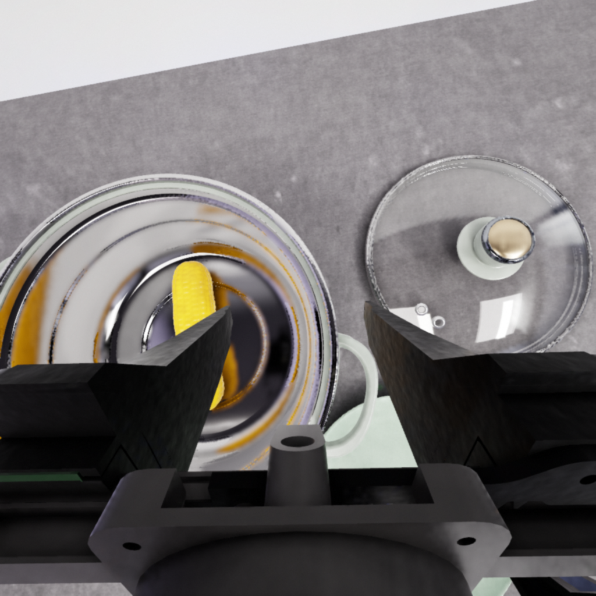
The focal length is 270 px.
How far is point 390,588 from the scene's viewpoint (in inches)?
1.21

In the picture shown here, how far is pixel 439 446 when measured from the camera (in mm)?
81

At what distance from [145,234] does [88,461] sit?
0.678 feet

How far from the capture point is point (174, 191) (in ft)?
0.617

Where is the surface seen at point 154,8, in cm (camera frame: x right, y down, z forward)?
(-16.8, -33.8, 31.1)

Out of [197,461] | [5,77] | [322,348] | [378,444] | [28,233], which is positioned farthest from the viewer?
[5,77]

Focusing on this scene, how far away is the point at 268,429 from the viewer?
0.747 feet

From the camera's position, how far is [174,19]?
12.74 inches

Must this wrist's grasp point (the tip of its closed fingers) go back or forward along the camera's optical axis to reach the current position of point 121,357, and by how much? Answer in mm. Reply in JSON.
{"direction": "forward", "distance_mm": 117}

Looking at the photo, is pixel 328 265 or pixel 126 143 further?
pixel 126 143

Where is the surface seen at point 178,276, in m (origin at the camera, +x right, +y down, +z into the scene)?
(-0.103, -0.019, 0.230)

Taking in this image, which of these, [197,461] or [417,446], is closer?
[417,446]

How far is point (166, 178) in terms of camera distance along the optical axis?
0.598 ft

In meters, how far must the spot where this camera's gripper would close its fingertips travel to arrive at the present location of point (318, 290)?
0.036

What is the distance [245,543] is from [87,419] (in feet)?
0.163

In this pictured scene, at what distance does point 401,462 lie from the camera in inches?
10.62

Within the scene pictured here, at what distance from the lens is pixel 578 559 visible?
4.9cm

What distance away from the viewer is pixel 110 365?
0.203 ft

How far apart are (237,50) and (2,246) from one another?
0.400 meters

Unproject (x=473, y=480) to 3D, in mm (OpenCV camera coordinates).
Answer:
(25, 26, 38)

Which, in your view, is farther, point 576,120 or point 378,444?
point 576,120

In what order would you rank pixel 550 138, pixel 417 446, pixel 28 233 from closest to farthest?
1. pixel 417 446
2. pixel 550 138
3. pixel 28 233

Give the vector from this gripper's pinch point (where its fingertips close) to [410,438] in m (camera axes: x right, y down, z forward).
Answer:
(0.041, 0.043, -0.040)

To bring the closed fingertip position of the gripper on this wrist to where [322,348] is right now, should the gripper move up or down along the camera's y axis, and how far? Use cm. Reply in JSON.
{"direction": "down", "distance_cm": 2.3}

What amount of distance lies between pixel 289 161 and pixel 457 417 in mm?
331

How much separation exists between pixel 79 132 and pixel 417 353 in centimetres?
48.2

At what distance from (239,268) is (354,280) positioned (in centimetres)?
13.0
